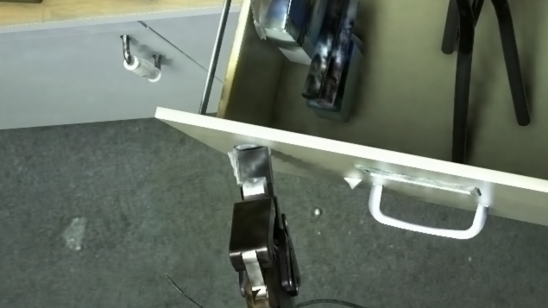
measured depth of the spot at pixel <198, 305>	2.28m.
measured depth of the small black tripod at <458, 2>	1.06m.
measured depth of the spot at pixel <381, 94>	1.21m.
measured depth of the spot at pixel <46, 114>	2.13m.
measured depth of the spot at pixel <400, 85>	1.20m.
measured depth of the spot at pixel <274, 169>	1.20m.
